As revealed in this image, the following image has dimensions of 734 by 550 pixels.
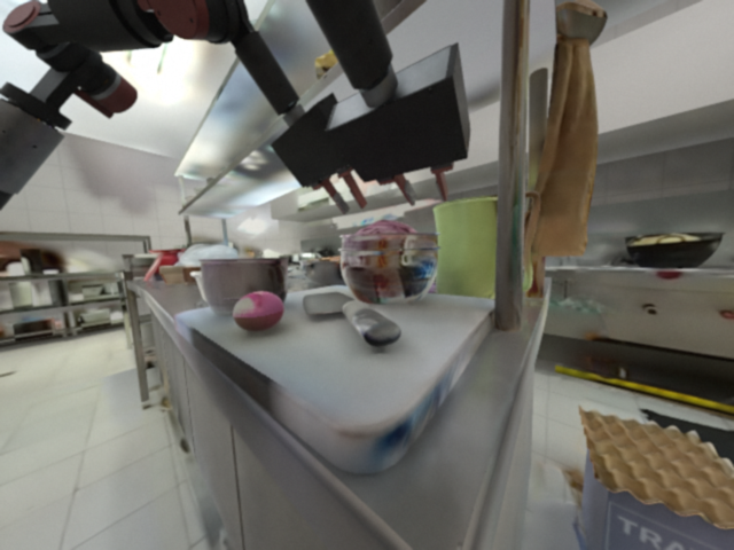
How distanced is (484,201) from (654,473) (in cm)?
79.9

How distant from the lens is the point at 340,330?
23.8 cm

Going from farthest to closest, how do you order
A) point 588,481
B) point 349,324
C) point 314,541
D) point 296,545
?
point 588,481 > point 296,545 > point 314,541 > point 349,324

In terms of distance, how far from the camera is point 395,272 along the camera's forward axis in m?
0.320

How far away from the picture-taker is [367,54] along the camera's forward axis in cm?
17.6

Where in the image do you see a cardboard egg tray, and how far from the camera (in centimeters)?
(685,460), 55.0 centimeters

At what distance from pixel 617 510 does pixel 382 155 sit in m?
0.985

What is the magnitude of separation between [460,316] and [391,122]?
0.757 feet

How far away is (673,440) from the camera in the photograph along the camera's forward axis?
2.041ft

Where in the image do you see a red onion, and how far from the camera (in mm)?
(270, 309), 230 mm

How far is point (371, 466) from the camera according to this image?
0.103m

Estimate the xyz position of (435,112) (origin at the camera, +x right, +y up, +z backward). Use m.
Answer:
(0.064, 0.151, -0.205)

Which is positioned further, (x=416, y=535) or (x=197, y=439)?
(x=197, y=439)

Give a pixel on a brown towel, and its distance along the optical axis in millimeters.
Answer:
(578, 107), 362 millimeters

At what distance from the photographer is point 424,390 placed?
0.429 feet

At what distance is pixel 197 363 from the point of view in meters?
0.261

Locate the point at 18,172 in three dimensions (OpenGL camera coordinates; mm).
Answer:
(-507, 149, -319)

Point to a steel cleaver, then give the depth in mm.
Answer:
(383, 337), 177 mm

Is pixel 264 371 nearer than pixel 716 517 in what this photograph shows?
Yes

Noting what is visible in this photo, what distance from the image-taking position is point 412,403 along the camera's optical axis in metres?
0.119

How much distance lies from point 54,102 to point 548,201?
795 mm
